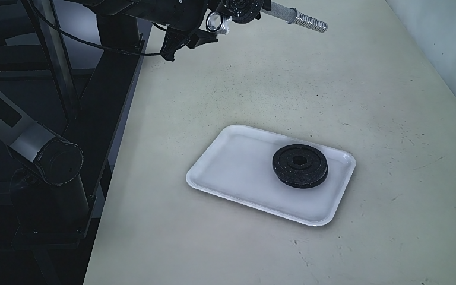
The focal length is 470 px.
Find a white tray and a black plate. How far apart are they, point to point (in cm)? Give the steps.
White tray: pixel (221, 165), depth ≈ 86.5 cm
Black plate: pixel (306, 173), depth ≈ 79.9 cm
Gap across the image ≈ 14.5 cm
Depth gap = 86.5 − 79.9 = 6.6 cm
Straight-line distance = √(gap across the image² + depth gap²) = √(14.5² + 6.6²) = 15.9 cm
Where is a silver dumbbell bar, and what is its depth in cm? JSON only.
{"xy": [295, 17], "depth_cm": 97.9}
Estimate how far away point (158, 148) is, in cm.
91.9
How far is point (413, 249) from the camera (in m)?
0.704
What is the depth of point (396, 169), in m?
0.844
